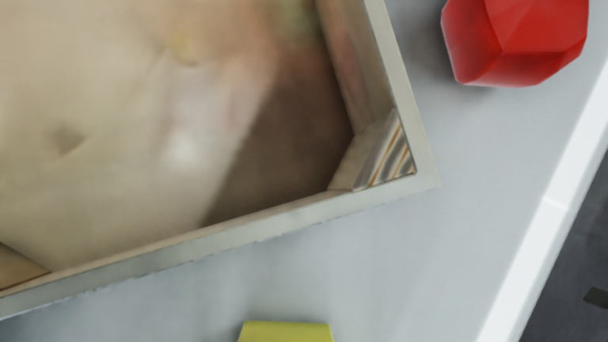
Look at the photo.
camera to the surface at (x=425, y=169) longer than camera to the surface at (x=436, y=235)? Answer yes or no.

No.

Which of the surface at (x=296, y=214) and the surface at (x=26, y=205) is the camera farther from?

The surface at (x=26, y=205).

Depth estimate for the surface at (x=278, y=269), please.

About 15.8 centimeters.

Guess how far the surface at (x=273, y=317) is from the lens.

About 15.7 centimeters.

